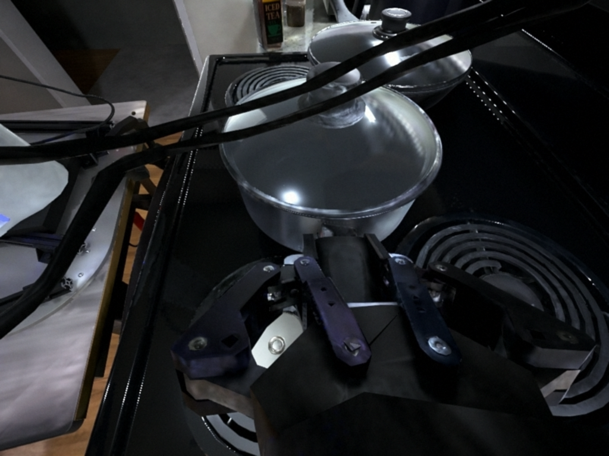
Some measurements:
So how far away from us is the tea bottle near x=265, y=29 in this picture? Tell me briefly.
Looks like 63.6 cm.
How far apart are the tea bottle near x=265, y=29 and the surface at x=454, y=303 in real space, point to point? Tell me briefly.
Just about 78.4 cm.
What's the depth of the surface at x=38, y=382 in this frame? Answer in a sentence.
It's roughly 29.1 cm from the lens.
